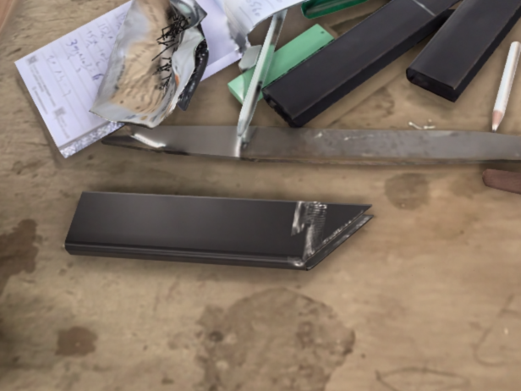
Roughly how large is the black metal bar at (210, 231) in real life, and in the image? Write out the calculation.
Physical size ≈ 18.1 cm
Edges: (71, 225), (348, 237)
Size in pixels = √((348 − 71)² + (237 − 225)²) = 277 px
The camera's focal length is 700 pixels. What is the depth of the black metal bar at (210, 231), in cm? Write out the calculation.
Distance = focal length × physical size ÷ size in pixels = 700 × 18.1 ÷ 277 = 45.7 cm
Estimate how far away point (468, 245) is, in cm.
42.9
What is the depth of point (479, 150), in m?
0.458
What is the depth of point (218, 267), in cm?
44.7
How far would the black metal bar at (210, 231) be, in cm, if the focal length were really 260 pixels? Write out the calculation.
Distance = focal length × physical size ÷ size in pixels = 260 × 18.1 ÷ 277 = 17.0 cm
